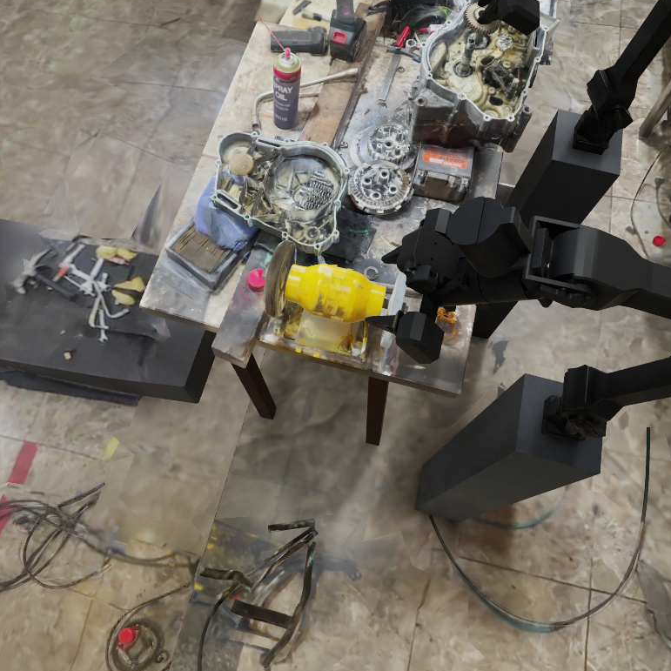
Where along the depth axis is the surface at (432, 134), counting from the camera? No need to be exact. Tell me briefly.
Roughly 43 in from the viewpoint.

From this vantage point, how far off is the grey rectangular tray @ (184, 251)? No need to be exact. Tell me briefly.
Somewhere near 41 in.

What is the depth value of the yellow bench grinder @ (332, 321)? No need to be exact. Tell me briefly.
Approximately 38 in.

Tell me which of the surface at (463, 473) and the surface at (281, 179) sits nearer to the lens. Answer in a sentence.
The surface at (281, 179) is closer.

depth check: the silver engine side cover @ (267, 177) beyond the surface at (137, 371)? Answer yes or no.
no

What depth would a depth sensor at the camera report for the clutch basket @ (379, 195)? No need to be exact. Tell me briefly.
44 in from the camera.

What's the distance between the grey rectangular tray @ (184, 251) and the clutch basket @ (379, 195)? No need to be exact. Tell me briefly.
15 in

